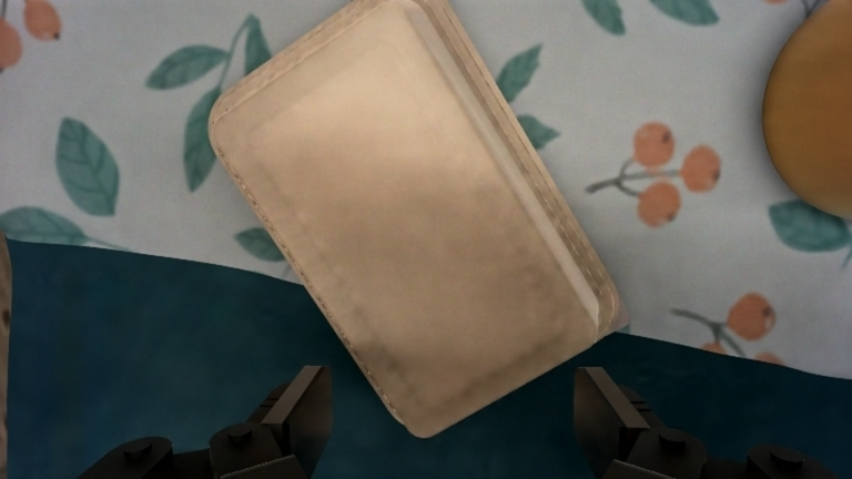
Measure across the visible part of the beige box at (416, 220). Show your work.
Real size ≈ 16.6 cm
Endpoints: (306, 34), (515, 388)
Size in the image = sqrt((515 - 306)^2 + (388 - 34)^2) = 411 px
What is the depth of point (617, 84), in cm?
21.0
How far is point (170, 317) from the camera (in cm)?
23.5
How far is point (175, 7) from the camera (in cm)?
21.2
